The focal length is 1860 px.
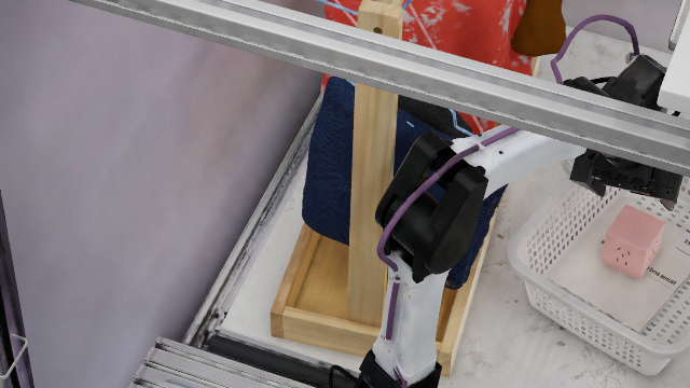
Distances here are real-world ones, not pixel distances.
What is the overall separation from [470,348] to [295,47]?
1020 millimetres

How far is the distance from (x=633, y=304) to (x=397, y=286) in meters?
0.49

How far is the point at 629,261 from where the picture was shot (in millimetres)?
2438

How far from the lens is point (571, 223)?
246.5 centimetres

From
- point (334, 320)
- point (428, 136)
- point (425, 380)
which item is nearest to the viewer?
point (428, 136)

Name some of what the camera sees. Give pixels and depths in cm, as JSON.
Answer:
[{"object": "white plastic basket", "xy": [516, 262], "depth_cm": 234.2}, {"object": "pink socket cube", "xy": [622, 240], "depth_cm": 241.9}]

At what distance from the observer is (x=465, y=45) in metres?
2.38

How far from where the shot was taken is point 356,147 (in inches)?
82.80

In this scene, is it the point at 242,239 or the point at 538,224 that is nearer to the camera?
the point at 538,224

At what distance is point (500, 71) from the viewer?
4.610 feet

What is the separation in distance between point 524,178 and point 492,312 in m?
0.24

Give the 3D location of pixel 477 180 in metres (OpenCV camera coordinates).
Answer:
(0.139, -0.014, 1.954)

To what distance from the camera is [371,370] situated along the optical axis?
2.19 m

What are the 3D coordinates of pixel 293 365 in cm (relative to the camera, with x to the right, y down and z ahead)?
(-6.5, 21.9, 237.2)

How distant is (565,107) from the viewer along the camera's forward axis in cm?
138.2

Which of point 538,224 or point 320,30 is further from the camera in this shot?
point 538,224

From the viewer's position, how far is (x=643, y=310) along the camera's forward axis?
242.0cm

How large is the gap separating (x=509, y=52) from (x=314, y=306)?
42.3 centimetres
